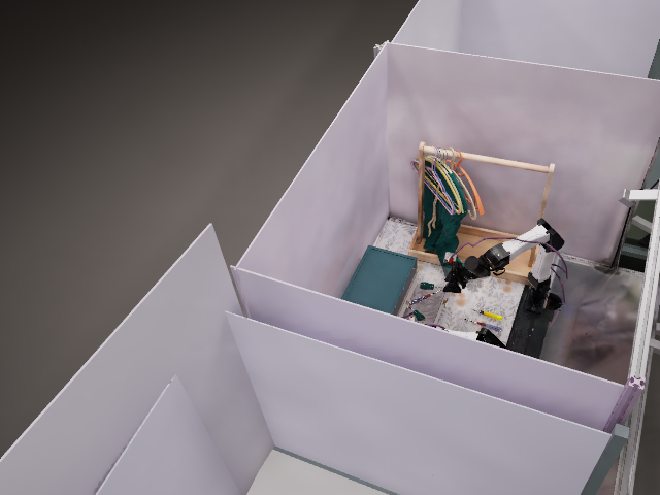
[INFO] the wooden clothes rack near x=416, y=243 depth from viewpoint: 3.0 meters
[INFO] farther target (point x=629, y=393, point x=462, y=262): point x=462, y=262
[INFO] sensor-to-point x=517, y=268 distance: 2.9 meters
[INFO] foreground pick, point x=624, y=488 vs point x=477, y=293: point x=624, y=488
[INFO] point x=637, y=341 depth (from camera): 1.5 meters
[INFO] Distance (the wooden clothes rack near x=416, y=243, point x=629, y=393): 1.7 meters
